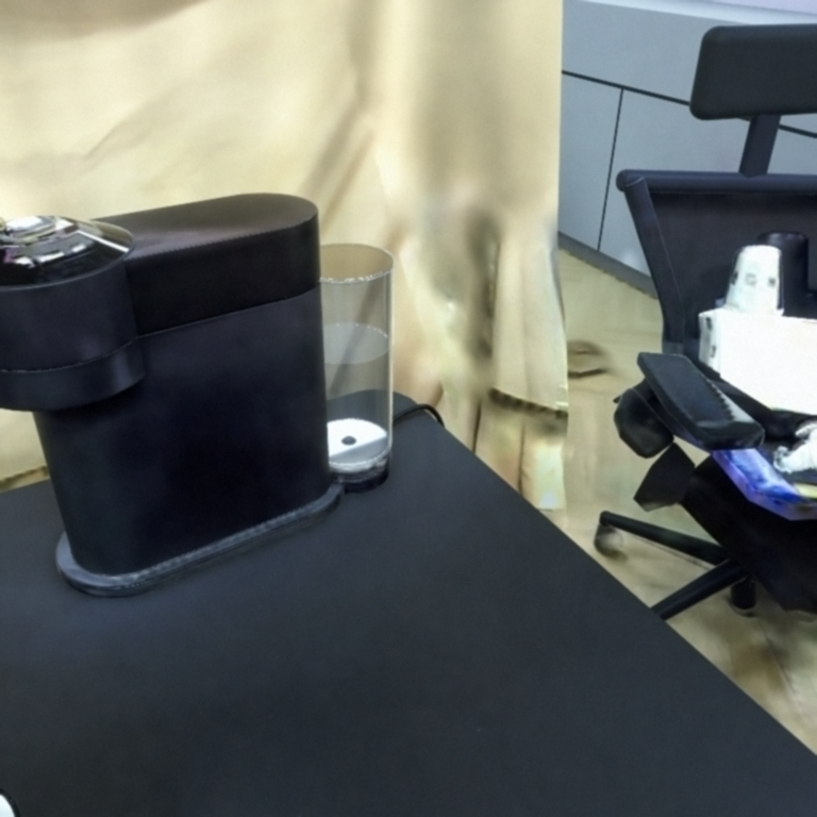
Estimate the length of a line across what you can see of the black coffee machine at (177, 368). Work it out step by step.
Physical size: about 31.1 cm
Opposite edges: (130, 213), (234, 557)
Size in the image = sqrt((234 - 130)^2 + (557 - 213)^2) = 359 px
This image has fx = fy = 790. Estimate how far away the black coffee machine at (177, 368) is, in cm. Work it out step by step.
Depth = focal length * physical size / size in the image = 790 * 31.1 / 359 = 68.4 cm
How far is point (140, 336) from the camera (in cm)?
59.1
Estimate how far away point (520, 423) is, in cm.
118.0
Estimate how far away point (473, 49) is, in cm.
87.3
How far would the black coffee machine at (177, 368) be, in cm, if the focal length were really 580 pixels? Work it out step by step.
Depth = focal length * physical size / size in the image = 580 * 31.1 / 359 = 50.2 cm
